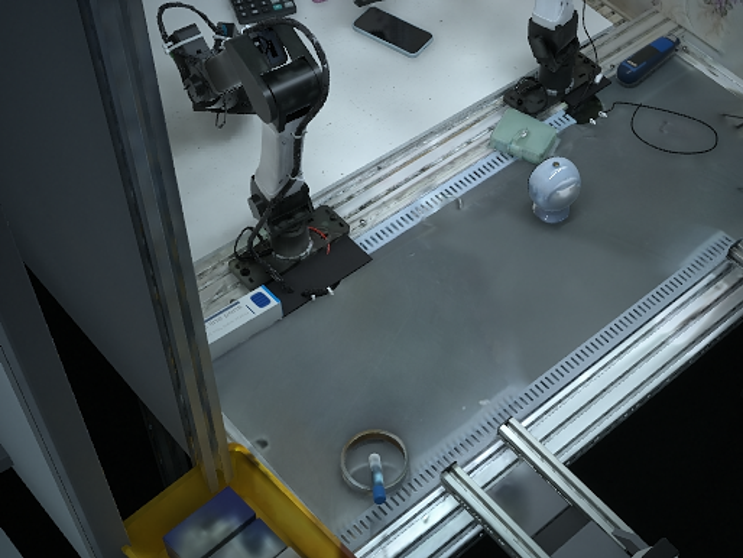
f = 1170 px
Query: For my lab report, what is the width of the light green case at (534,146)?
(1) 17 cm
(2) 11 cm
Result: (2)
Query: How far is the light green case at (534,146) from the black phone at (404,36)?
(1) 26 cm
(2) 37 cm
(3) 53 cm
Result: (2)
Query: Which is farther from the spot the photo was taken from, the light green case at (534,146) or the box at (229,512)?
(1) the light green case
(2) the box
Result: (1)
Query: How far does the camera sit from the black phone at (404,36)?
(1) 221 cm
(2) 148 cm
(3) 331 cm
Result: (1)
